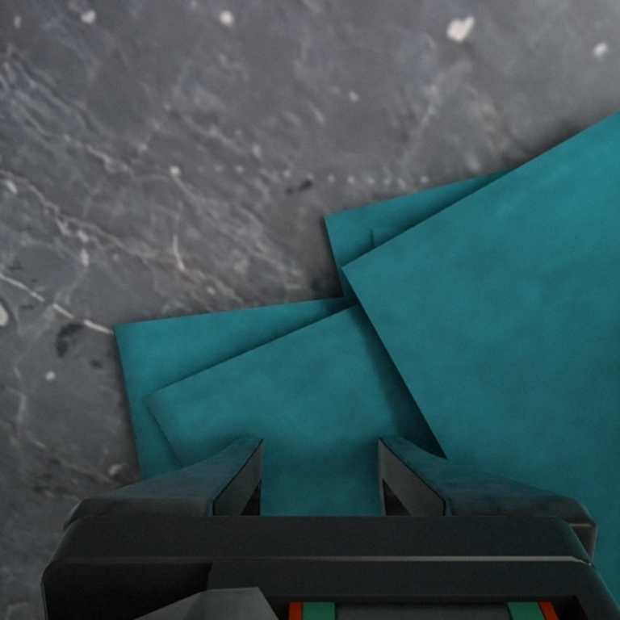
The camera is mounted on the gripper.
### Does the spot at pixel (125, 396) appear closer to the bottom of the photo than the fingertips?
no

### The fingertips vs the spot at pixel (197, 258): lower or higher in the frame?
lower

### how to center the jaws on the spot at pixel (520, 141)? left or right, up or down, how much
right by 47 millimeters / up by 75 millimeters

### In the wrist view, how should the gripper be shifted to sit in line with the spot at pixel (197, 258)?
left by 30 millimeters / up by 47 millimeters

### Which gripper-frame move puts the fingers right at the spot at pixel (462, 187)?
right by 33 millimeters / up by 65 millimeters / forward by 13 millimeters

